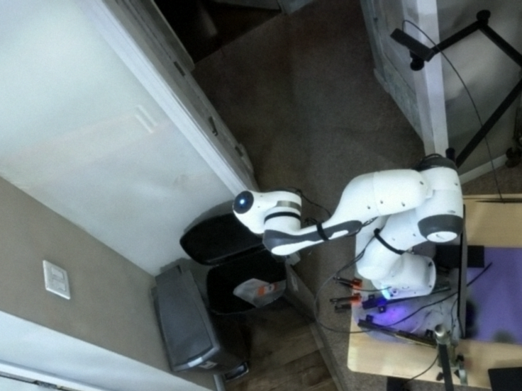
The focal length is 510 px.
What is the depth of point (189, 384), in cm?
241.6
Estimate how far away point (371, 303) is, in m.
1.837
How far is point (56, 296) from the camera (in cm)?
172.4
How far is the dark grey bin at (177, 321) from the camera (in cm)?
252.3
